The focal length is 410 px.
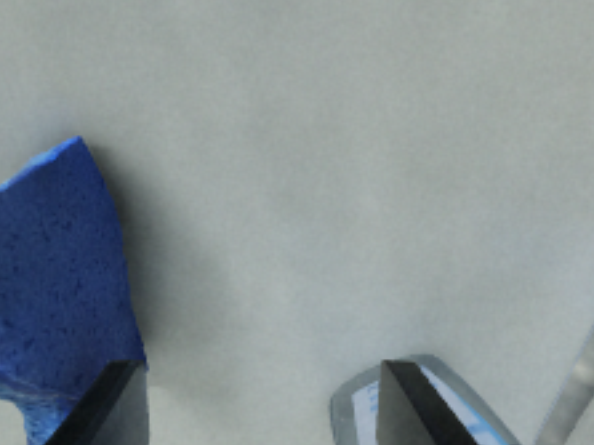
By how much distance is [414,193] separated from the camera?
19.0 cm

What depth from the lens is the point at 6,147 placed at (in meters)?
0.130

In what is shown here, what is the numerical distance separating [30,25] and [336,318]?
0.572 feet

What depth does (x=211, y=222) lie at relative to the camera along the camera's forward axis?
0.166 meters

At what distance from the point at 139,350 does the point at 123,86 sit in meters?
0.109

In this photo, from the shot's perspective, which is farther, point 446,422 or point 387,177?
point 387,177

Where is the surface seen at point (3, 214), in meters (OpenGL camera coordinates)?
(-0.070, 0.001, -0.091)

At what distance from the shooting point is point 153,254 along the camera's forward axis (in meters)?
0.164

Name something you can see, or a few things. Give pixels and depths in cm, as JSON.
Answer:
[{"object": "blue sponge", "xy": [46, 323], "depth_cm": 9.9}]

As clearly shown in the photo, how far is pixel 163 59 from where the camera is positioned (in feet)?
0.439

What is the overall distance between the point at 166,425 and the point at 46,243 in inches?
6.12

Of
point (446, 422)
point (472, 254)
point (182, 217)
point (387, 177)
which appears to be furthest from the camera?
point (472, 254)

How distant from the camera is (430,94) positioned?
0.170 m

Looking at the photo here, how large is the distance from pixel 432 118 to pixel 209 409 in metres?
0.185

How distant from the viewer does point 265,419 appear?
0.237 meters

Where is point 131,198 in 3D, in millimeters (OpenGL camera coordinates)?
(-64, 8, -151)

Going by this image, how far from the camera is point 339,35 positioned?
5.84 inches

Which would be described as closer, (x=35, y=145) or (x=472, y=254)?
(x=35, y=145)
